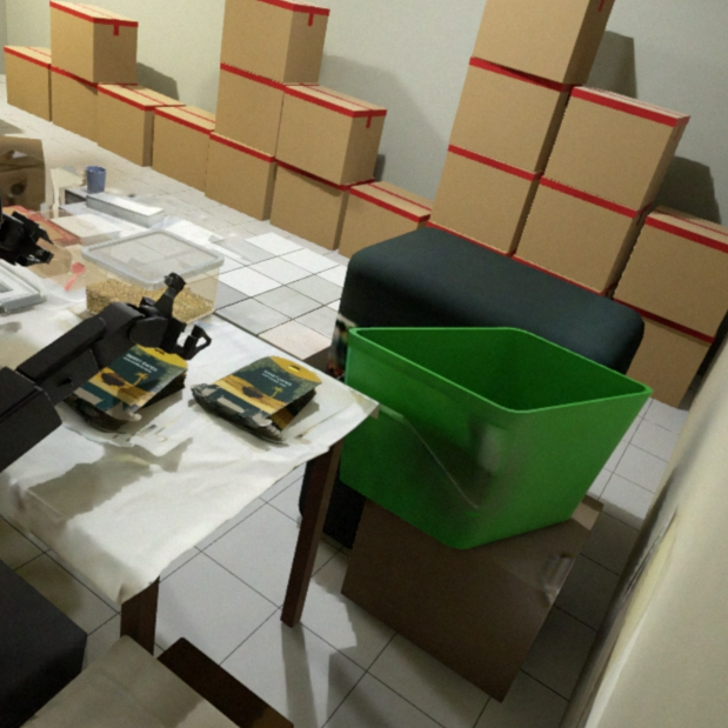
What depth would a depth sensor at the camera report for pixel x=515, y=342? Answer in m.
1.78
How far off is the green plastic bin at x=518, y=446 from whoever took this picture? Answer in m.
1.48
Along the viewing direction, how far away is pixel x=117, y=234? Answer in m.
2.89
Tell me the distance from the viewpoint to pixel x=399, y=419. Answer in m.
1.58
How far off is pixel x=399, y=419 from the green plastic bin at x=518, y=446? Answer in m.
0.28
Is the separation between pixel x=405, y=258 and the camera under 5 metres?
Yes.
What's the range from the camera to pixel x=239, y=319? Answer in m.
2.57
